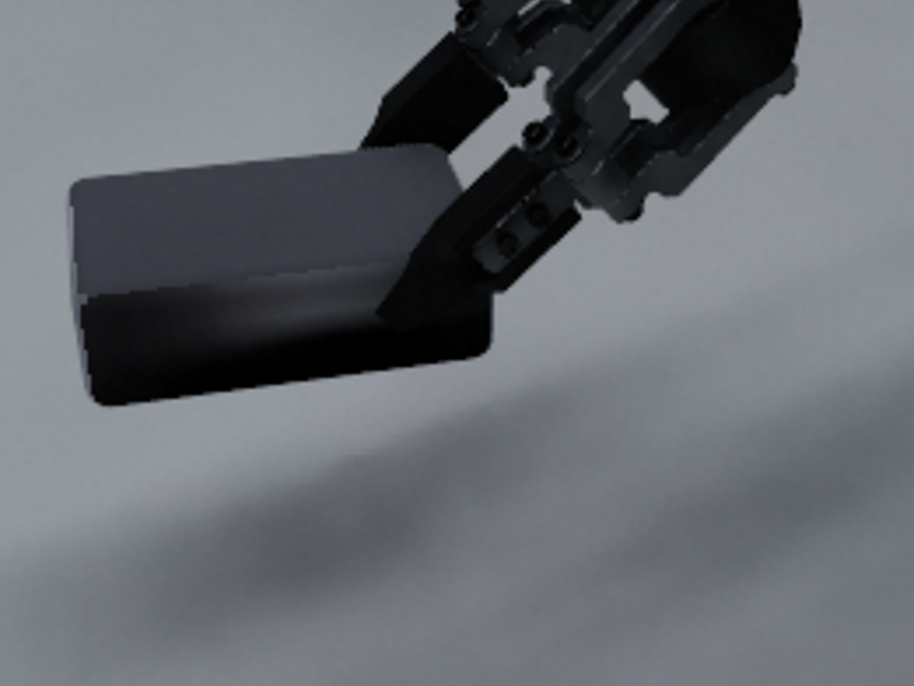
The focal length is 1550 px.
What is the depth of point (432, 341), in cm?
38.1
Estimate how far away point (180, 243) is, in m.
0.368
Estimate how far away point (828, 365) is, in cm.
52.1
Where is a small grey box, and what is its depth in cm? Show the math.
Pixel: (330, 229)
Edge pixels: (70, 296), (412, 250)
Size in the image = sqrt((412 - 70)^2 + (296 - 250)^2) = 345 px
True size: about 7.9 cm
Depth = focal length * true size / size in the image = 1550 * 7.9 / 345 = 35.5 cm
